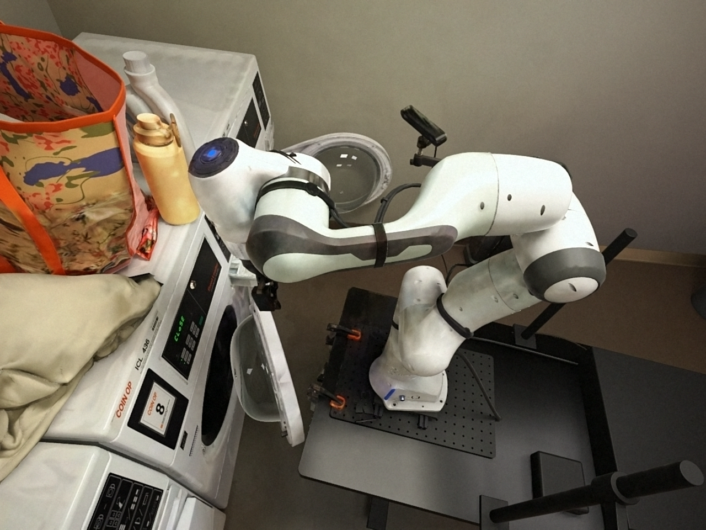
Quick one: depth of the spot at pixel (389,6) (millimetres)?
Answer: 1472
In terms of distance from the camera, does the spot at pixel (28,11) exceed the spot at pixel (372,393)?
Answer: yep
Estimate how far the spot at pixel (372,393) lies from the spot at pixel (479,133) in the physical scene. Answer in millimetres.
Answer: 1435
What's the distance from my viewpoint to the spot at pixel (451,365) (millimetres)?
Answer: 1164
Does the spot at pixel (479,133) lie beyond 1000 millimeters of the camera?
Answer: yep
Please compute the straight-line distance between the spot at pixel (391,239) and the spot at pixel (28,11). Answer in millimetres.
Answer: 1790
